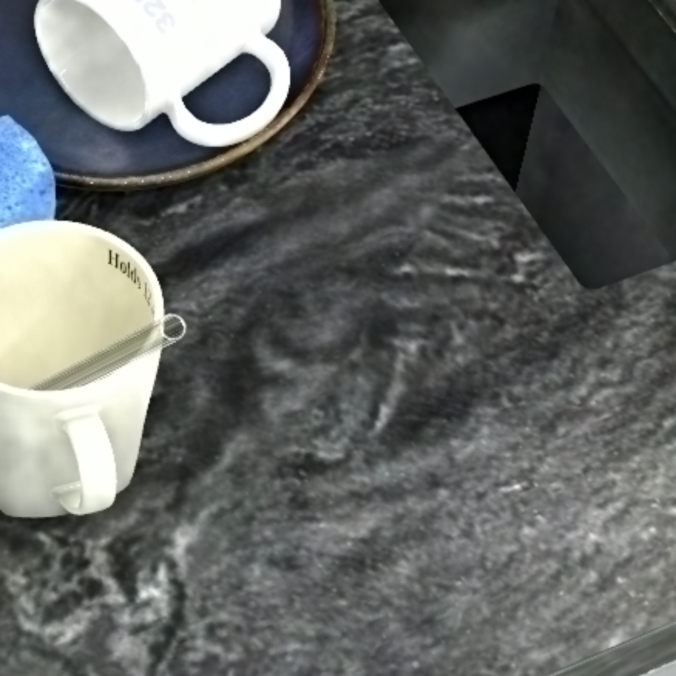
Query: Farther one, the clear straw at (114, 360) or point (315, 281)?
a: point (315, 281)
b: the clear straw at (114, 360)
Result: a: point (315, 281)
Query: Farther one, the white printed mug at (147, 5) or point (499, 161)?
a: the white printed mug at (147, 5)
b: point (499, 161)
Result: b: point (499, 161)
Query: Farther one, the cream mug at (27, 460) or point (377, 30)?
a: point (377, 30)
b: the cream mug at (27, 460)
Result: a: point (377, 30)
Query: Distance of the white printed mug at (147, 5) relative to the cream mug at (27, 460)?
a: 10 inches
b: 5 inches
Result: a: 10 inches
